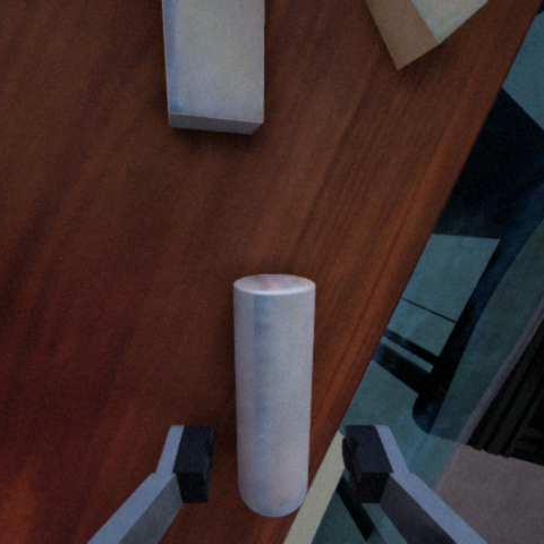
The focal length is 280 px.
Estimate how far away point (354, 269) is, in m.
0.128
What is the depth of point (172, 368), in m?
0.112
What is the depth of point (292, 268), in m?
0.119
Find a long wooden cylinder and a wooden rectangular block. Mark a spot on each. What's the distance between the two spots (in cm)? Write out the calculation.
Long wooden cylinder: pixel (277, 359), depth ≈ 9.2 cm
Wooden rectangular block: pixel (215, 50), depth ≈ 8.1 cm
Offset across the image ≈ 9.6 cm
Depth offset = 9.2 - 8.1 = 1.1 cm
Total distance = sqrt(offset across the image^2 + depth offset^2) = sqrt(9.6^2 + 1.1^2) = 9.7 cm
